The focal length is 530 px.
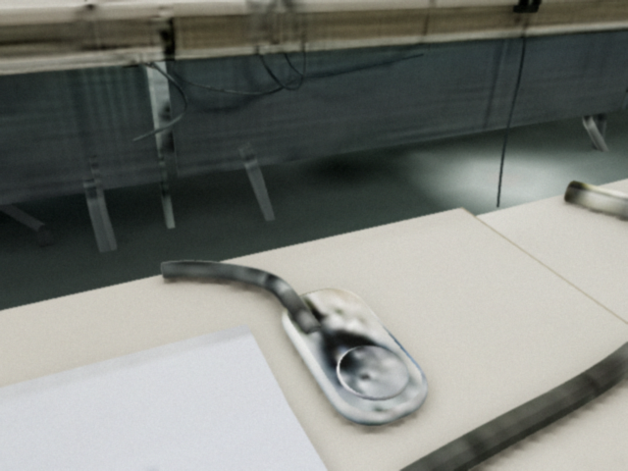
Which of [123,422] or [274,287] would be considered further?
[274,287]

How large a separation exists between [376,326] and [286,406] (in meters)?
0.064

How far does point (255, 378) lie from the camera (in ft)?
0.773

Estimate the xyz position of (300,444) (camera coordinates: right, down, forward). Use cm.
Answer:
(-0.5, 8.0, 20.2)

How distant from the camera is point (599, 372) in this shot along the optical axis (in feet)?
0.773

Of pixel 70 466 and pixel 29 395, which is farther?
pixel 29 395

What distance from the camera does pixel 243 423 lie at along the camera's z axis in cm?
21.3

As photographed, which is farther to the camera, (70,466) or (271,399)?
(271,399)

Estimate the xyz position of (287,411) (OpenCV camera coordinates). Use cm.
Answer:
(-1.1, 7.3, 21.9)

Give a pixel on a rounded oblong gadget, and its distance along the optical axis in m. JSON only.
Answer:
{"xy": [354, 388], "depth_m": 0.226}

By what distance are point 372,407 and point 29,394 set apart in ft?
0.478

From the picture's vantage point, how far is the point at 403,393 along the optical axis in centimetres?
22.6

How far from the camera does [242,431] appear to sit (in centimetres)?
20.9

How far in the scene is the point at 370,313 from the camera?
269 mm

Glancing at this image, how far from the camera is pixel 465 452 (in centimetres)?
19.9

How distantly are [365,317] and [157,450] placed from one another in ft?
0.379

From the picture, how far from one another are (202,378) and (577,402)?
0.163m

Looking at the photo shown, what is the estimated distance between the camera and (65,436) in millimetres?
206
